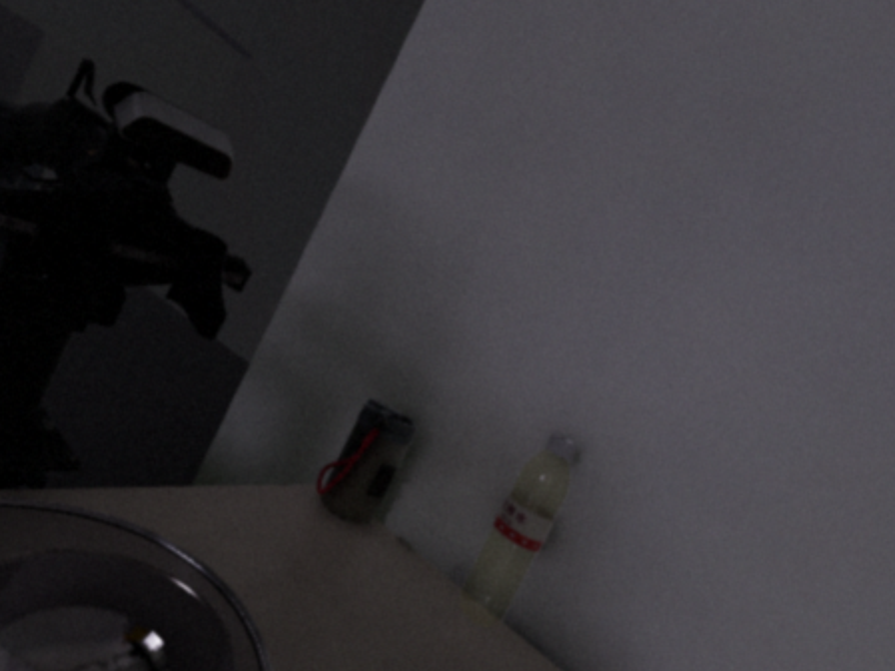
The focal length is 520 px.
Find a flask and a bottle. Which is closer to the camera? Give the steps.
Flask: at (370, 484), depth ≈ 65.6 cm
Bottle: at (530, 514), depth ≈ 55.6 cm
Depths: 55.6 < 65.6
Answer: bottle
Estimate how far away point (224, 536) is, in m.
0.500
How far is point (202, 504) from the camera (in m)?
0.537
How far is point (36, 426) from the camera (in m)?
0.426
